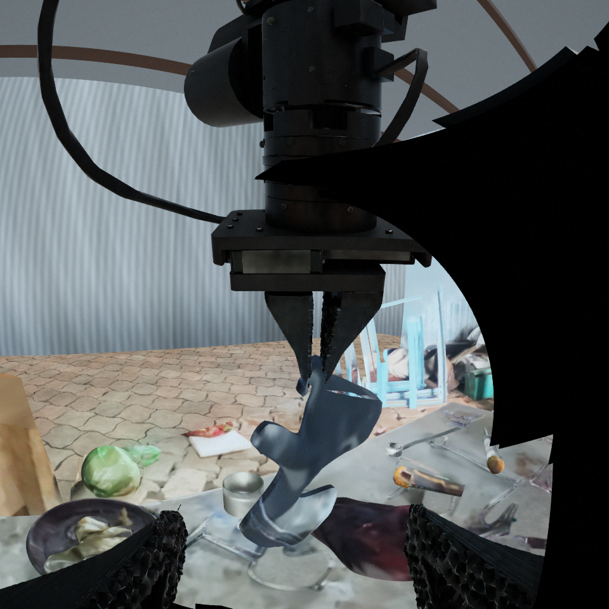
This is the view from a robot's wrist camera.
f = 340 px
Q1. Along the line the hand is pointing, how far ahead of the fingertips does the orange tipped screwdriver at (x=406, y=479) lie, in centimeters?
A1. The orange tipped screwdriver at (x=406, y=479) is 26.5 centimeters ahead.

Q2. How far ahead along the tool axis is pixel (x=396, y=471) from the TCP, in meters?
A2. It's 0.281 meters.

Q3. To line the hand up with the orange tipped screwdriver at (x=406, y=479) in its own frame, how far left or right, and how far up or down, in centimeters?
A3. The sideways and vertical offset from the gripper's axis to the orange tipped screwdriver at (x=406, y=479) is 16.3 centimeters right and 20.2 centimeters down.

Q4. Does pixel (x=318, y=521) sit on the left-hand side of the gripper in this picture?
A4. no

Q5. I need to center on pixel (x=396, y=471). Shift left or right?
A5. Should be right.

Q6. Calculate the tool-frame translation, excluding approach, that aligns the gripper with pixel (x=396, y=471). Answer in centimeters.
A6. To line the gripper up with pixel (x=396, y=471) in its own frame, it should move 15.3 centimeters right and 19.8 centimeters down.

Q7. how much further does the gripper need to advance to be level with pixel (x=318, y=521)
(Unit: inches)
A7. Roughly 4.4 inches.

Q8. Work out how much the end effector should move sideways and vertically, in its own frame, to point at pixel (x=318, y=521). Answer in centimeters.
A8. The in-plane displacement from the gripper axis to pixel (x=318, y=521) amounts to 2.5 centimeters right and 11.1 centimeters down.

